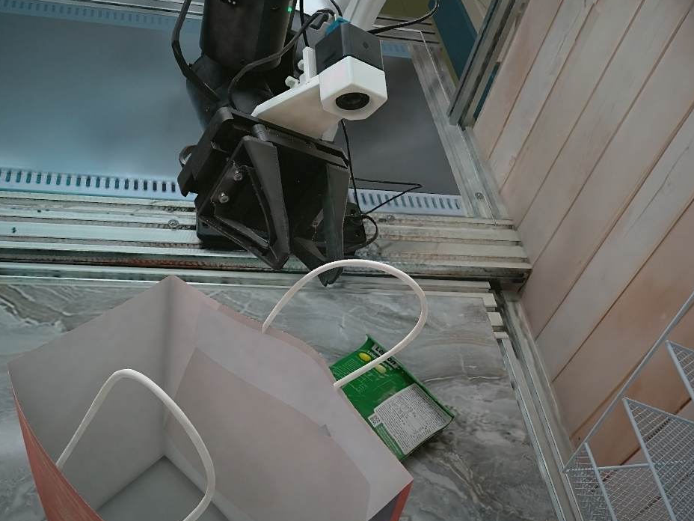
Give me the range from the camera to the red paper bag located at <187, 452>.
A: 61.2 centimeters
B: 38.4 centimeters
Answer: A
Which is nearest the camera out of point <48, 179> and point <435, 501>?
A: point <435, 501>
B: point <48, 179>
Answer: A
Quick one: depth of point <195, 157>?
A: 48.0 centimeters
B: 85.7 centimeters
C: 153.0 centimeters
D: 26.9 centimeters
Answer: A
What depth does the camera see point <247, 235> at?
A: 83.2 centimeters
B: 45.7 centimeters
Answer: B
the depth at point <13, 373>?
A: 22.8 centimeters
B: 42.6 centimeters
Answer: B
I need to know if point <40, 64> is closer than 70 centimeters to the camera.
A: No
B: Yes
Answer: A
